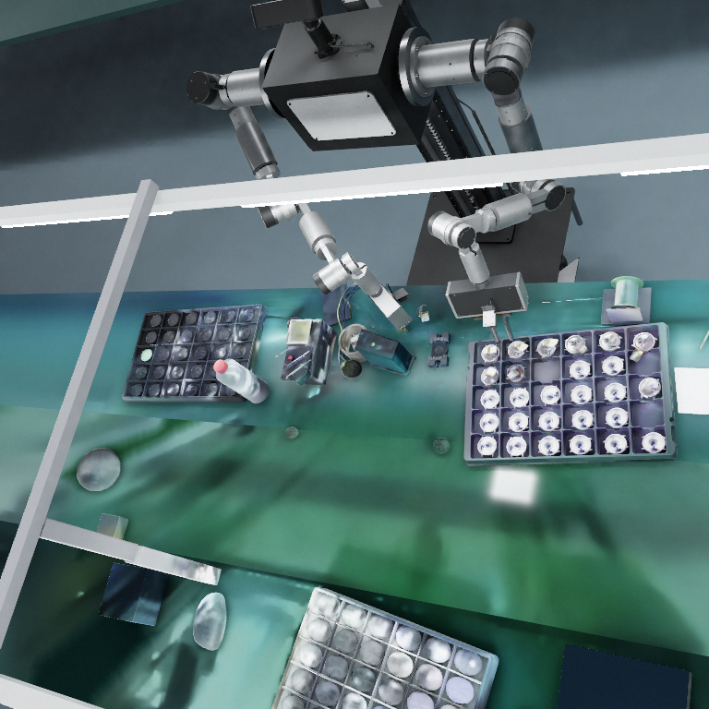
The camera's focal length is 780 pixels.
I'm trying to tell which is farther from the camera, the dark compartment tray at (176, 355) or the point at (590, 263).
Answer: The point at (590, 263) is the farther one.
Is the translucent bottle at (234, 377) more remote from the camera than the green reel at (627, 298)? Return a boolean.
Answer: true
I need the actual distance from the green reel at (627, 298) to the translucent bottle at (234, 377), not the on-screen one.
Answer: It's about 0.96 m.
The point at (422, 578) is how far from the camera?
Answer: Approximately 1.73 m.
